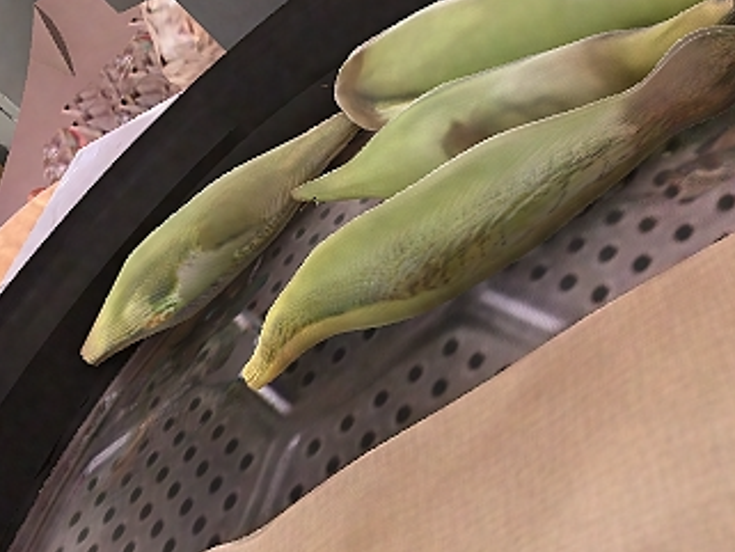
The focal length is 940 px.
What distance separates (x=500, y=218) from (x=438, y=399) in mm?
66

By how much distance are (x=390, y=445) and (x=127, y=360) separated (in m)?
0.23

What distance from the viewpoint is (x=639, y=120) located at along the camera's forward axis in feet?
1.01

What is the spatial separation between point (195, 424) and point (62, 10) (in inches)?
83.72

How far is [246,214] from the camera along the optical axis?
481 millimetres

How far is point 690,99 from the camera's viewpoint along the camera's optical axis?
0.978 feet

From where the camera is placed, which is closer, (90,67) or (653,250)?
(653,250)

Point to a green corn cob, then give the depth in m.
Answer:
[200, 264], 0.484 m

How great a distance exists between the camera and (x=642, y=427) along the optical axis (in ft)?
0.86

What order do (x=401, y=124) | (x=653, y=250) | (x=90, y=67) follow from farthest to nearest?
1. (x=90, y=67)
2. (x=401, y=124)
3. (x=653, y=250)

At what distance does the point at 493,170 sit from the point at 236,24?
702 mm

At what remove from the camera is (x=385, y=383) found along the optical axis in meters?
0.36

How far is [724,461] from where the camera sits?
0.24 meters

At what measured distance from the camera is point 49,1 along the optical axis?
2295 millimetres

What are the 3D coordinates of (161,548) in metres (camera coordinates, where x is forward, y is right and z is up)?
(0.397, -0.082, -0.107)

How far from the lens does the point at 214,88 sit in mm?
532

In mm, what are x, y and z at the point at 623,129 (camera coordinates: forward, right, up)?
(310, 86, 49)

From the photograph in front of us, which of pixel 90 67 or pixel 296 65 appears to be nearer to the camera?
pixel 296 65
